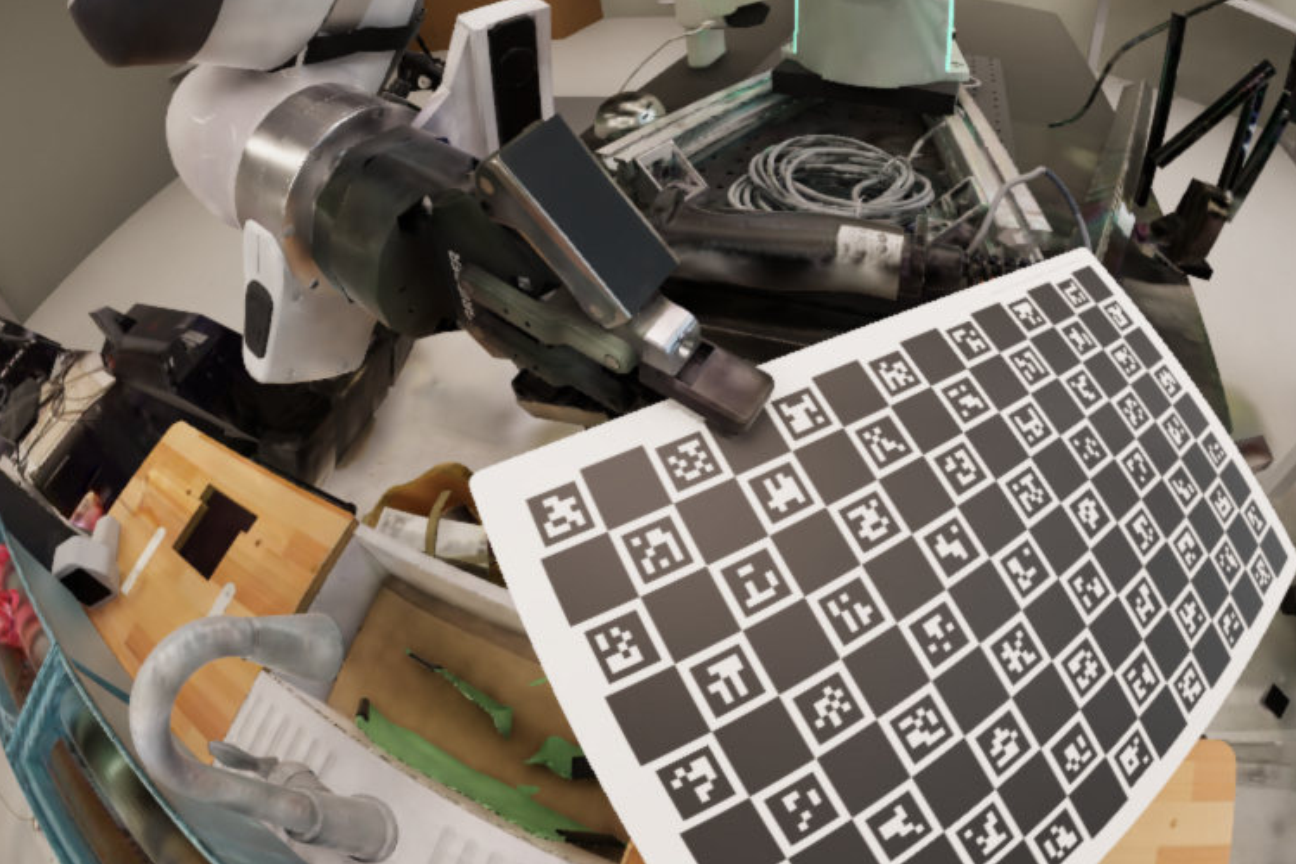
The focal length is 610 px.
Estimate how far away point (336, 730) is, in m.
0.337
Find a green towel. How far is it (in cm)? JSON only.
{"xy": [527, 809], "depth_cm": 37.2}
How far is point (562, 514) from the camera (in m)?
0.161
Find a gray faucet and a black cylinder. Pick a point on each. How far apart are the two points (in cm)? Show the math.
Gray faucet: at (192, 645), depth: about 17.3 cm
Black cylinder: at (788, 265), depth: about 35.4 cm
Offset across the image: about 31.7 cm
Depth offset = 35.4 - 17.3 = 18.1 cm
Straight-line distance = sqrt(offset across the image^2 + depth offset^2) = sqrt(31.7^2 + 18.1^2) = 36.5 cm
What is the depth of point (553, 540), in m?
0.157
